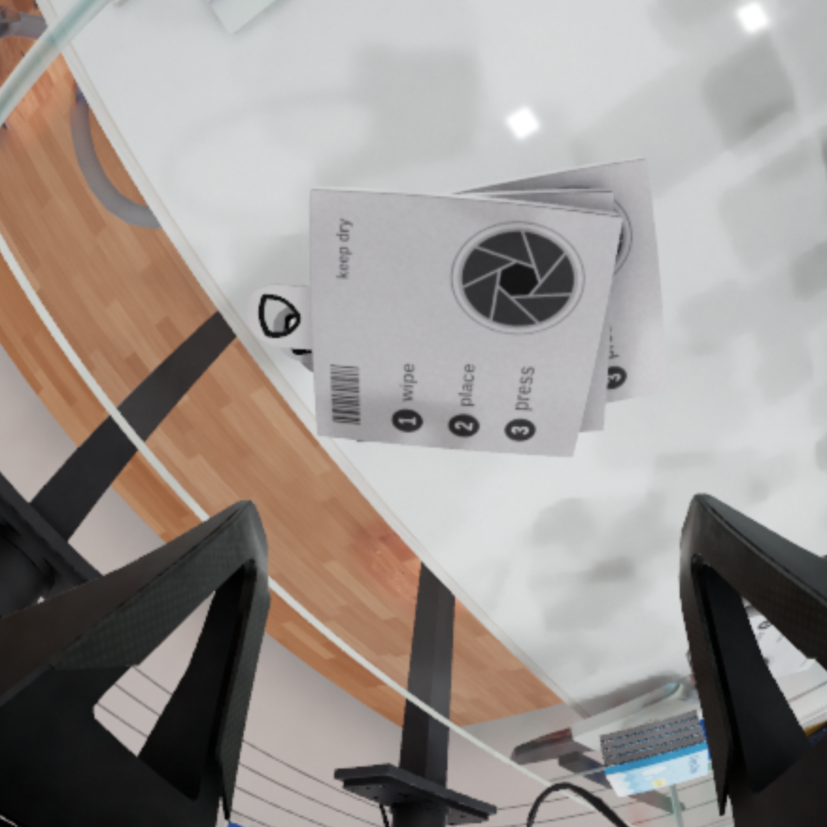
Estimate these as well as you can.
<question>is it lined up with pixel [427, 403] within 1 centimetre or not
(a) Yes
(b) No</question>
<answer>b</answer>
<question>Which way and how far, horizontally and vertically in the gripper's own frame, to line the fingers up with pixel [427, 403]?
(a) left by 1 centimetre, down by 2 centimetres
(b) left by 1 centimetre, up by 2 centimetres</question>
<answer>a</answer>
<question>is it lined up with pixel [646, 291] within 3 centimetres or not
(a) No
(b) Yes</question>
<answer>a</answer>
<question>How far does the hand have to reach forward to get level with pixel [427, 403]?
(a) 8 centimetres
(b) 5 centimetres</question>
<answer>a</answer>
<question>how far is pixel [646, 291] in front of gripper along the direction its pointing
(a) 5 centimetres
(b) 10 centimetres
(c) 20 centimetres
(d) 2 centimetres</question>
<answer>b</answer>
